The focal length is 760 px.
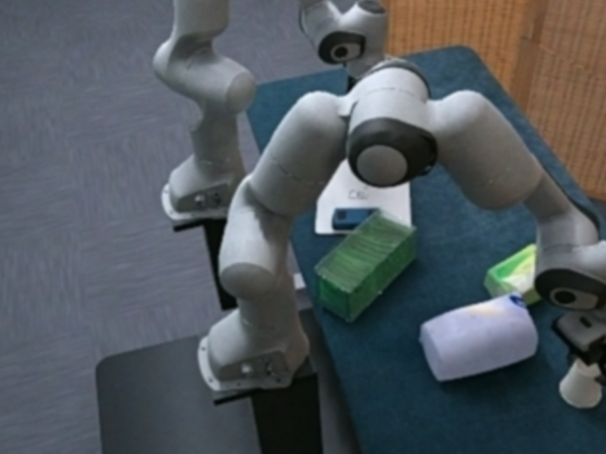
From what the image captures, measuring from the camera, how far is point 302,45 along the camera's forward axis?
3752 millimetres

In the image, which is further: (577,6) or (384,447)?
(577,6)

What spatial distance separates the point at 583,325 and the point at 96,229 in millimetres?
2108

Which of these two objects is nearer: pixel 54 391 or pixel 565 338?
pixel 565 338

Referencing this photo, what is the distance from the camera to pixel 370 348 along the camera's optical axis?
1525 mm

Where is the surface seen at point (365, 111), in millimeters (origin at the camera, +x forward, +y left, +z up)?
(1030, -84, 155)

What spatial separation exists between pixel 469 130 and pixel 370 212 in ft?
2.459

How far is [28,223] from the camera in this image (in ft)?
9.714

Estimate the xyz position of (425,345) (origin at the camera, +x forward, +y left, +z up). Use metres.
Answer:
(1.475, -0.240, -0.231)

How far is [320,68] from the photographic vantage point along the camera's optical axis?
360.0 cm

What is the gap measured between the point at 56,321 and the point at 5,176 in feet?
2.904

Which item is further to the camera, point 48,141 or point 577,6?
point 48,141

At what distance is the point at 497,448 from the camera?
1.354 meters

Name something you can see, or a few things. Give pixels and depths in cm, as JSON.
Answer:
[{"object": "lavender tissue pack", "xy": [504, 328], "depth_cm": 141.5}]

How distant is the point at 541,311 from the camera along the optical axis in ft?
5.147

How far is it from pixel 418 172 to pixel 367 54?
83.9 cm

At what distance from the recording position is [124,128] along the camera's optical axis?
3359 mm

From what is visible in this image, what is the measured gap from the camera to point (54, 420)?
231.4 cm
